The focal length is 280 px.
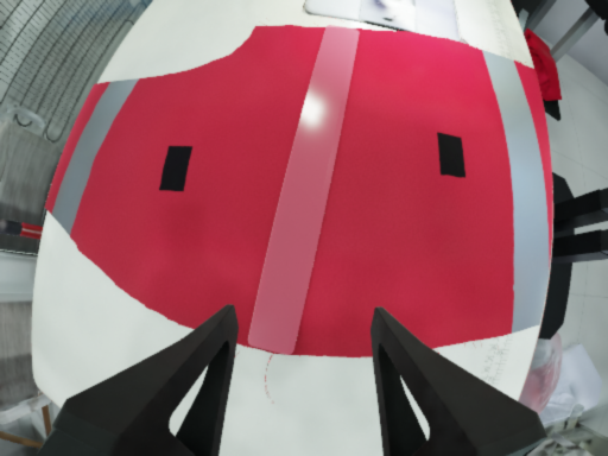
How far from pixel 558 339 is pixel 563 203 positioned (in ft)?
2.220

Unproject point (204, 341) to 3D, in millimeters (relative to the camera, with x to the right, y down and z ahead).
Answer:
(-30, 34, 74)

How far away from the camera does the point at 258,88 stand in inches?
8.76

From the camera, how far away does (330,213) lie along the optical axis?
20.3cm

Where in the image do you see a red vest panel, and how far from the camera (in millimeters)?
[456,116], 211 millimeters

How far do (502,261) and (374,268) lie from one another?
11.7 cm

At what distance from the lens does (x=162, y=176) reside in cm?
21.4

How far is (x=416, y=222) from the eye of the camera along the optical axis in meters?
0.199

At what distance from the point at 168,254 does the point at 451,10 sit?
0.417 meters

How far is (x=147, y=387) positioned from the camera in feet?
0.156

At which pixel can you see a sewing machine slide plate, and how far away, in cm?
(384, 18), 23.0 cm

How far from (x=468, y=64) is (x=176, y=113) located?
301 millimetres

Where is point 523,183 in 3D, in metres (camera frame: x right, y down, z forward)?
(0.205, -0.042, 0.199)

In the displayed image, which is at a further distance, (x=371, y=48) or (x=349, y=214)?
(x=371, y=48)

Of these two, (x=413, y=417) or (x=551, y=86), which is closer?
(x=413, y=417)

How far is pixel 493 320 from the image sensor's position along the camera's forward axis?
183 millimetres

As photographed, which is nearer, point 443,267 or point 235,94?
point 443,267

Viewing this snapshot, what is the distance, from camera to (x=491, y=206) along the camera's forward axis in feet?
0.648

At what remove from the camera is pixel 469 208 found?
0.650ft

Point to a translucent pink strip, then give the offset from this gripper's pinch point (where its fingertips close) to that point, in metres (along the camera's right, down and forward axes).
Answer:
(273, 305), offset (-0.022, 0.019, 0.083)
